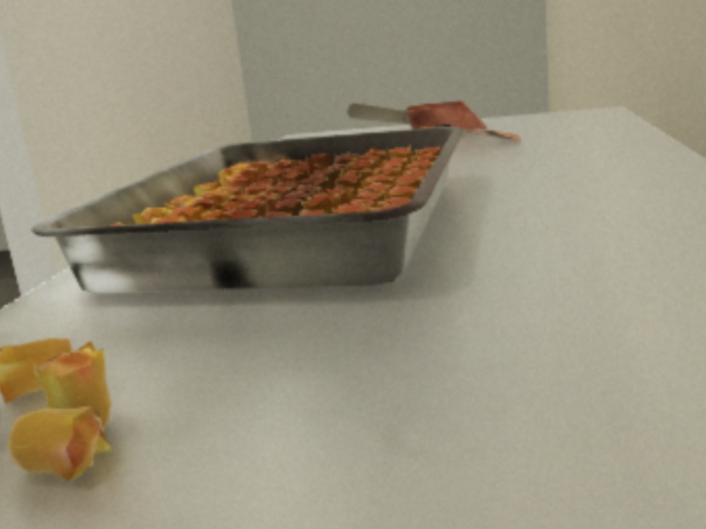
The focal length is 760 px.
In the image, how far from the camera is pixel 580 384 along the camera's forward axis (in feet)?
1.153

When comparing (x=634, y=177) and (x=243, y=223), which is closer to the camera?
(x=243, y=223)

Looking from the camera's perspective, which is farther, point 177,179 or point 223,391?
point 177,179

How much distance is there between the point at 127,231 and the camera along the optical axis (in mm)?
513

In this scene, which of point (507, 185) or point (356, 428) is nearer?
point (356, 428)

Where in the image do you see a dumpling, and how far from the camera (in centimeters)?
(57, 430), 31.7 centimeters

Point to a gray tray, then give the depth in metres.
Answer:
(335, 239), 0.498 metres

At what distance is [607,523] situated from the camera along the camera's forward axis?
0.256 m

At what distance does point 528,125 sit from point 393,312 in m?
0.785

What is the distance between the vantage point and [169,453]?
0.332 metres

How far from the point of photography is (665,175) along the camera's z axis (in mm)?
745

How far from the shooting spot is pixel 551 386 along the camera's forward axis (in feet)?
1.157

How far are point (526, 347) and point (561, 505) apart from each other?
0.137 m

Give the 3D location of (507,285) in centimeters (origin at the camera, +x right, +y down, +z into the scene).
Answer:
(10.0, 1.4, 49.1)

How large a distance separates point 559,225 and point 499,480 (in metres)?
0.365

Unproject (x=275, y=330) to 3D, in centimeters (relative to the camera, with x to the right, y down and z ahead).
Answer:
(-4.7, 4.0, 45.8)

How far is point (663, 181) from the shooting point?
721 millimetres

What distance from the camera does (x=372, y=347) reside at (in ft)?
1.374

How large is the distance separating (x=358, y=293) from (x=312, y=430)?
0.179 meters
